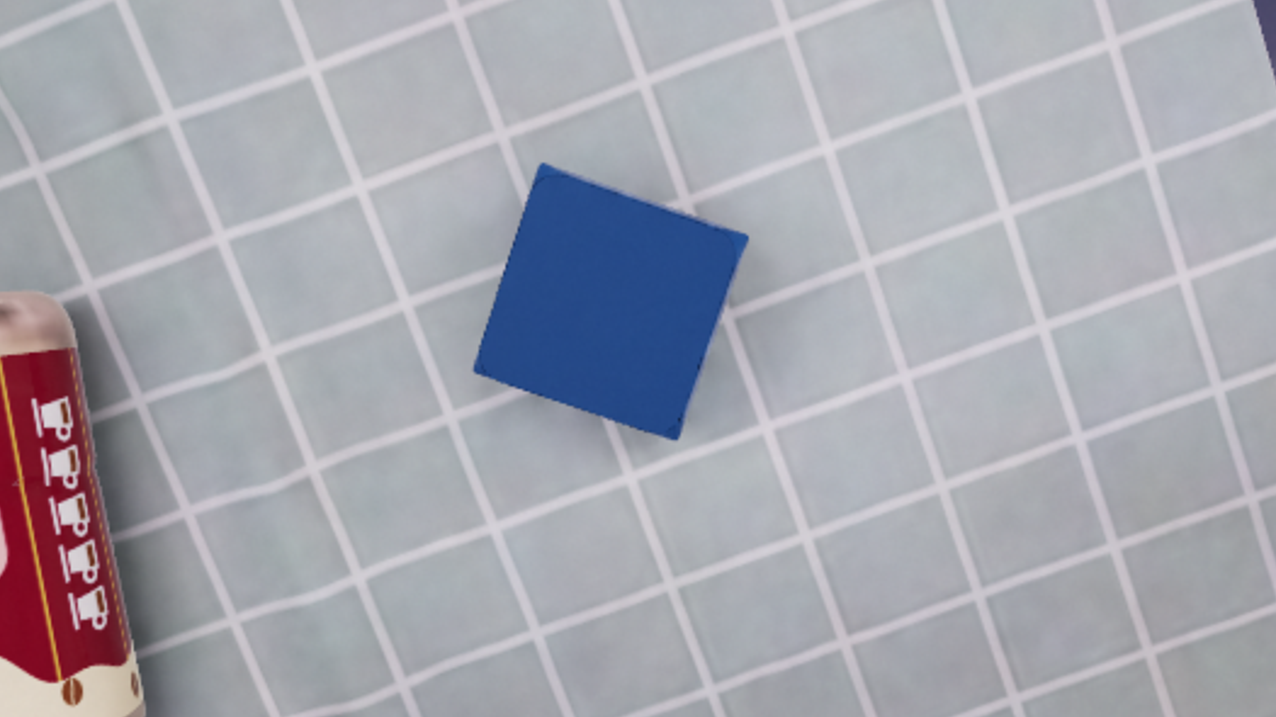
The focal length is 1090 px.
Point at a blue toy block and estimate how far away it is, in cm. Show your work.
Pixel: (635, 336)
Endpoints: (505, 266), (714, 339)
Size in the image = √((714 − 505)² + (339 − 266)²) = 221 px
Actual size ≈ 5.7 cm
Depth = focal length × actual size ÷ size in the image = 1090 × 5.7 ÷ 221 = 28.1 cm
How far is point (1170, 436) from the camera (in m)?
0.353
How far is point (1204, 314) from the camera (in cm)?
34.8
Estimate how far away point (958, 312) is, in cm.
34.7
